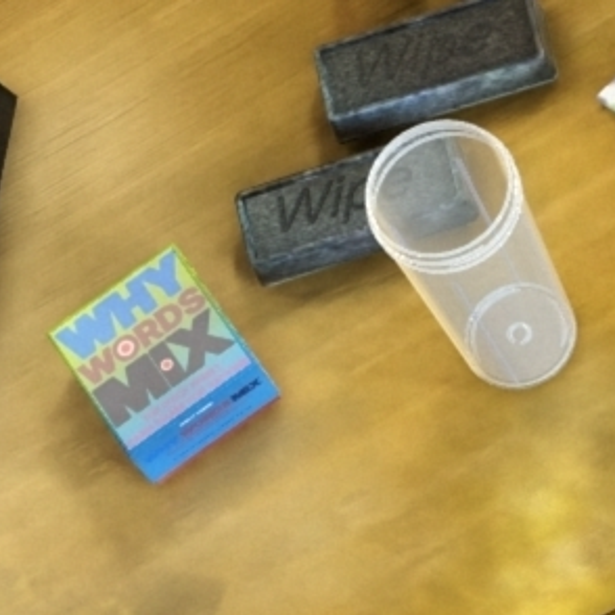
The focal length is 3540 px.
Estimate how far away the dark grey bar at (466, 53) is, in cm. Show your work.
True size ≈ 13.1 cm
Edges: (322, 97), (547, 29)
Size in the image = √((547 − 322)² + (97 − 29)²) = 235 px
Distance from the camera = focal length × true size / size in the image = 3540 × 13.1 / 235 = 197.3 cm
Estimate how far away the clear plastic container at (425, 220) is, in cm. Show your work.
True size ≈ 7.1 cm
Edges: (410, 282), (539, 230)
Size in the image = √((539 − 410)² + (282 − 230)²) = 139 px
Distance from the camera = focal length × true size / size in the image = 3540 × 7.1 / 139 = 180.8 cm
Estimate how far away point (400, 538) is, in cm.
191.7
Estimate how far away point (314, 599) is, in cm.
192.0
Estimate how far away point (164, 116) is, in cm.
205.1
